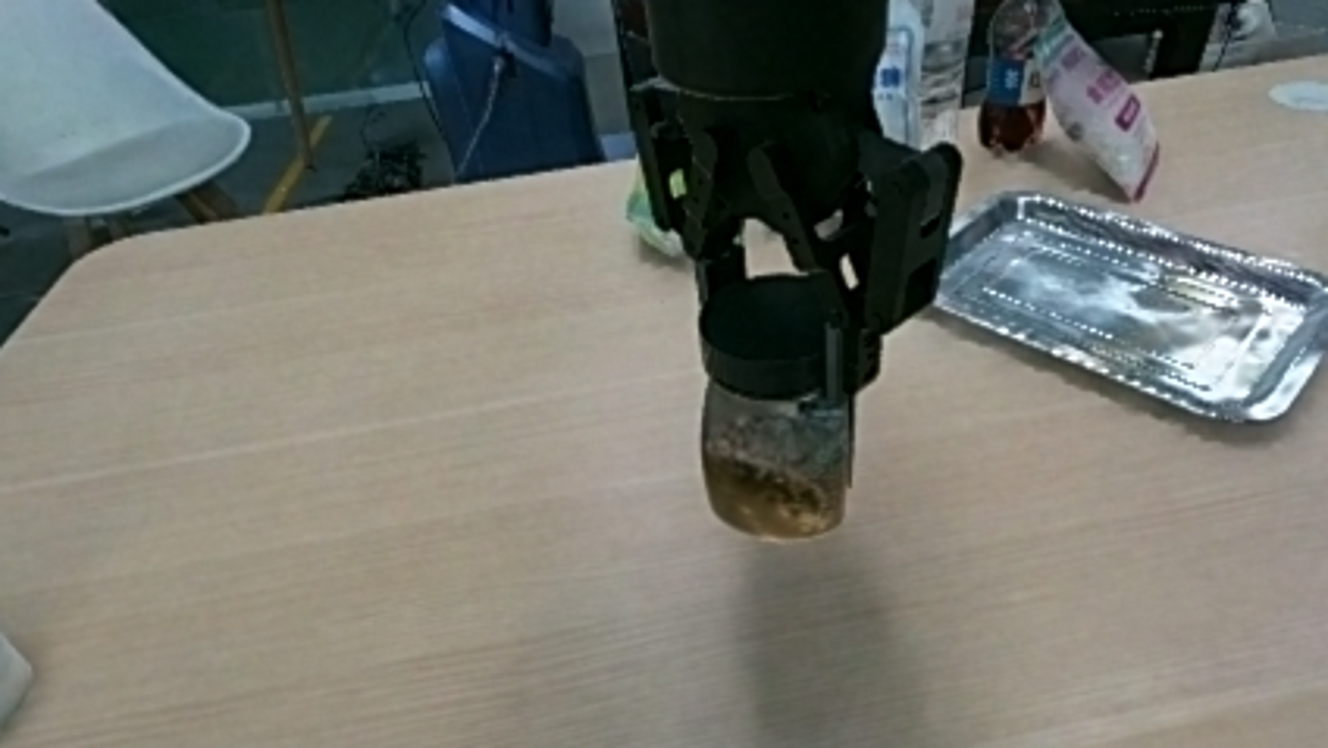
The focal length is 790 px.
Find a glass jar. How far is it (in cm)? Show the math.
Pixel: (809, 442)
Edge pixels: (701, 456), (851, 472)
Apparent size = sqrt((851 - 701)**2 + (472 - 456)**2) = 151 px
True size ~ 6.1 cm
Depth = focal length * true size / apparent size = 790 * 6.1 / 151 = 31.9 cm
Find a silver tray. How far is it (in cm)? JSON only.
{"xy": [1085, 273], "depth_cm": 57.7}
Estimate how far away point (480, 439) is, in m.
0.496
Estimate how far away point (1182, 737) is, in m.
0.326
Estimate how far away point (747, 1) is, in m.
0.211
